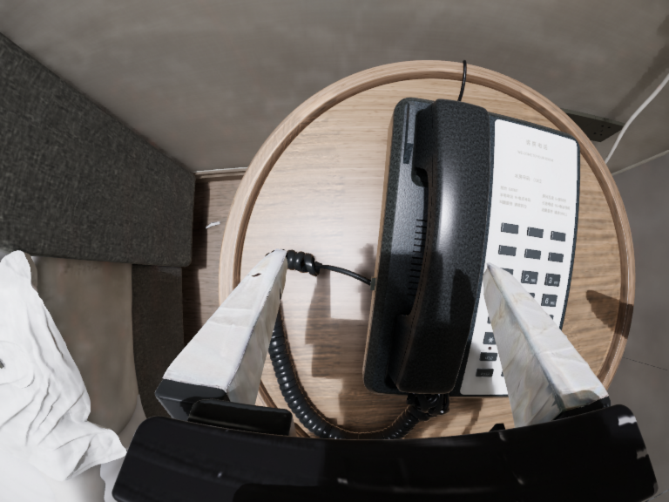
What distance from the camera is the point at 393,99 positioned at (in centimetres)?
26.7

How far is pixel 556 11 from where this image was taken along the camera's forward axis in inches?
8.78

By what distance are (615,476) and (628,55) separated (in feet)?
1.58

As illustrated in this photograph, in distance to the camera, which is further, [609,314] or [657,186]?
[657,186]

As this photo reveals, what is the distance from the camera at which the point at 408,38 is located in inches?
12.42

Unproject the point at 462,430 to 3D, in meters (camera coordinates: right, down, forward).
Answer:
(0.112, 0.157, 0.244)

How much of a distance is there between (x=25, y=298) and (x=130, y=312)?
0.26 metres

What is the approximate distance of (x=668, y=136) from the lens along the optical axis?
402 mm

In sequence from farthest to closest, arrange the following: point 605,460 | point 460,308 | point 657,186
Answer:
point 657,186 > point 460,308 > point 605,460

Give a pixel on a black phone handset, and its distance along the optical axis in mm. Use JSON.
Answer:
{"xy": [460, 171], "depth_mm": 172}

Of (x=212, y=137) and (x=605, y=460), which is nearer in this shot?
(x=605, y=460)

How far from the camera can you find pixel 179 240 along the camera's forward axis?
2.187ft

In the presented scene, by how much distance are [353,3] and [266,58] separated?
0.14m

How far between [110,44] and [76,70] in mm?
83

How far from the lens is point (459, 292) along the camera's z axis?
0.577ft

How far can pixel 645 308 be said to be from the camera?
0.57 meters

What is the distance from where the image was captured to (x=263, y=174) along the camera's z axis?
0.862ft

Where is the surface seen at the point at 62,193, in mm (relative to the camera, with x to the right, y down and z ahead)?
(-357, -75, 325)
